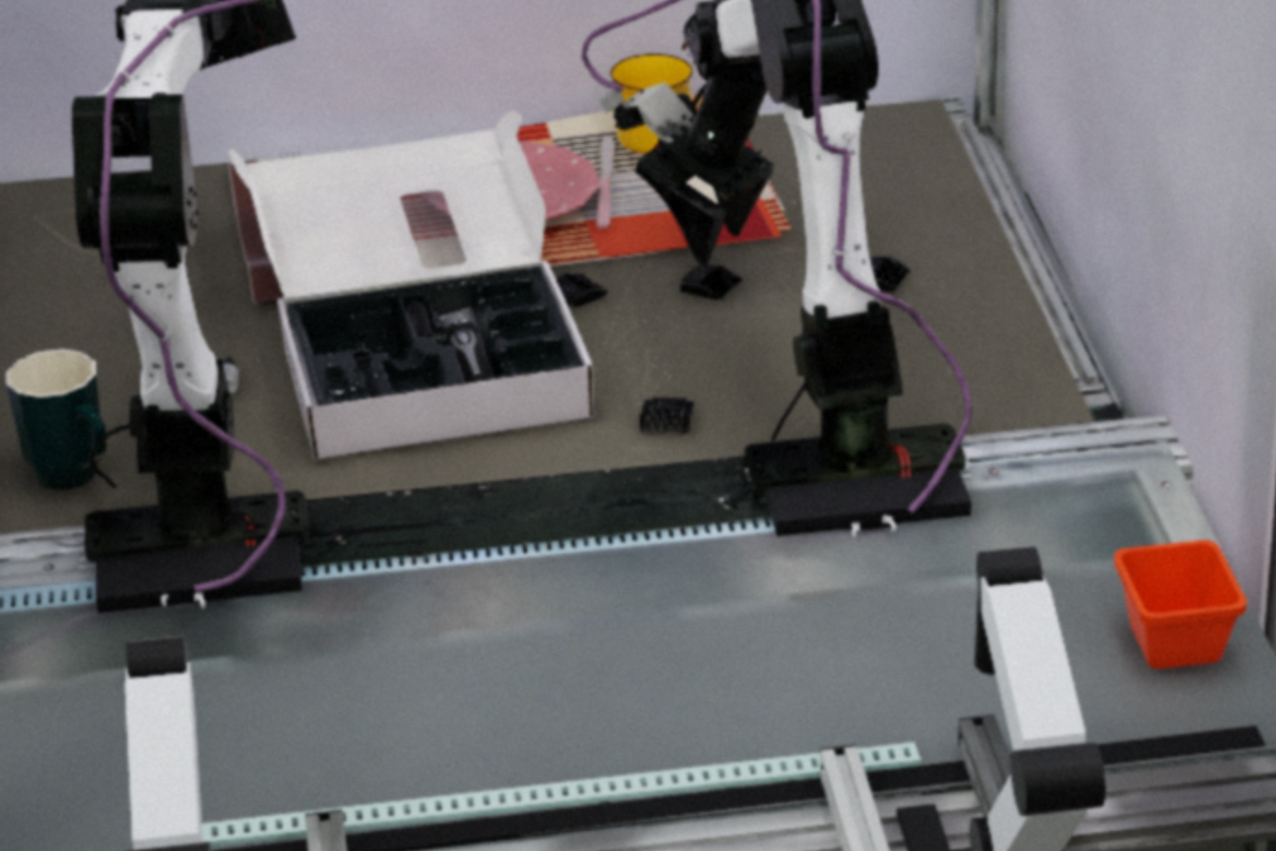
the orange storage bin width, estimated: 0.1 meters
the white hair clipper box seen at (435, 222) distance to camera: 3.3 meters
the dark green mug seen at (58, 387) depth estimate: 3.0 meters
